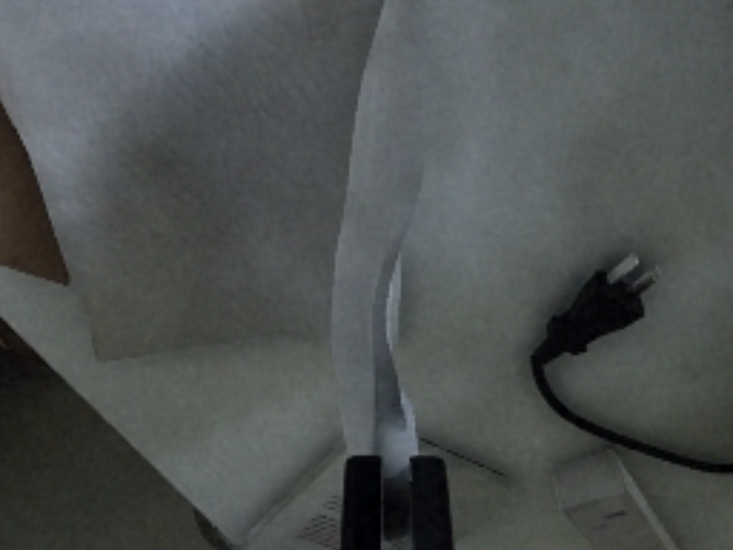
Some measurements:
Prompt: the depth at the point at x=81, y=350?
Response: 303 mm

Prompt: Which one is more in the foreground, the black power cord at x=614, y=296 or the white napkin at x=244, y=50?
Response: The white napkin

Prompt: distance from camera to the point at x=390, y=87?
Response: 130 mm

